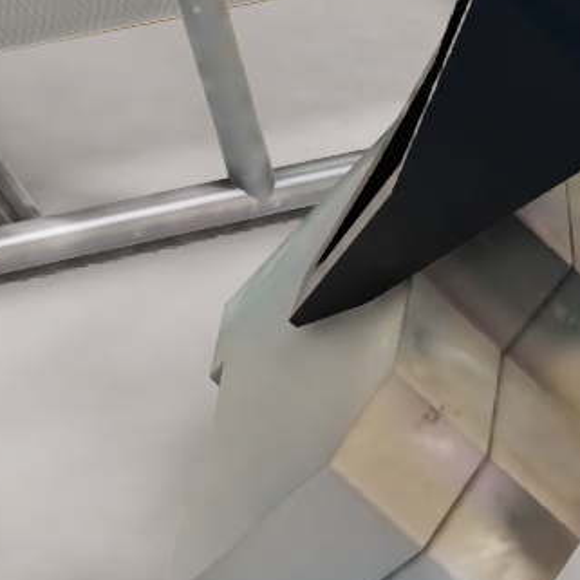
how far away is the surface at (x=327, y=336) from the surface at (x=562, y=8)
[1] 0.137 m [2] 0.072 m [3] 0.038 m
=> [2]
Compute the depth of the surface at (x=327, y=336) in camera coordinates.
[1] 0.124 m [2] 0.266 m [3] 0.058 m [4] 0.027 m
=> [2]
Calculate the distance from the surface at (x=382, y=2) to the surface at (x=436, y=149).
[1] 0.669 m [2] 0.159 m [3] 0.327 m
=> [3]
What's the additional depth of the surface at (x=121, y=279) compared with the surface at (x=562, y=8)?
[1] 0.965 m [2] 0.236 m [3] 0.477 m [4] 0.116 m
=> [2]
